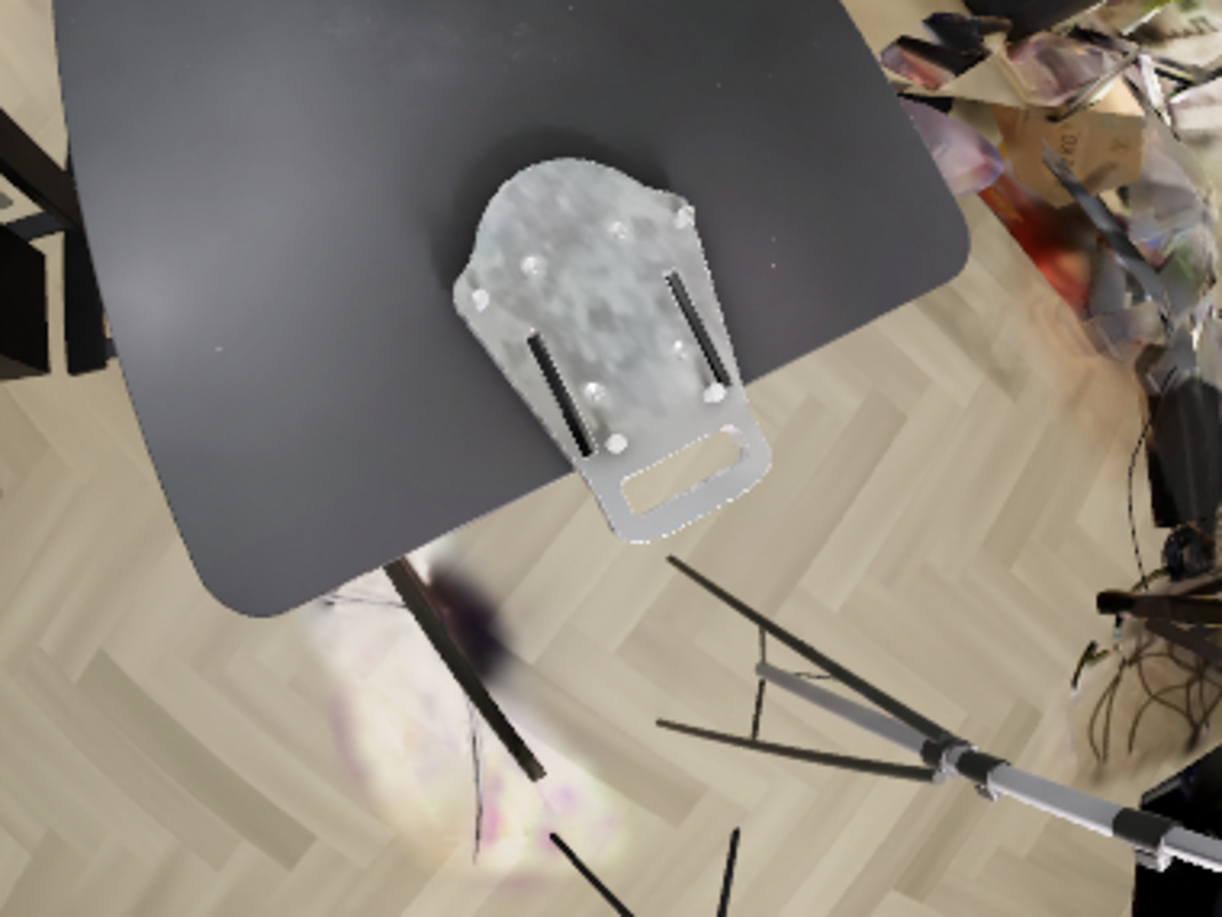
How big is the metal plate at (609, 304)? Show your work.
Actual size ≈ 28.4 cm
Opposite edges: (514, 174), (739, 495)
Size in the image = √((739 - 514)² + (495 - 174)²) = 392 px
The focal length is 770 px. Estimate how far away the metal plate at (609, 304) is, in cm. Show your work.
Depth = focal length · actual size / size in the image = 770 · 28.4 / 392 = 55.8 cm
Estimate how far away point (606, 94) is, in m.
0.597
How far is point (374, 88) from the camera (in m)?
0.539
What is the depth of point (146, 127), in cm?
47.5
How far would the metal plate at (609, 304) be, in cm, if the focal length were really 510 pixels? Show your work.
Depth = focal length · actual size / size in the image = 510 · 28.4 / 392 = 36.9 cm
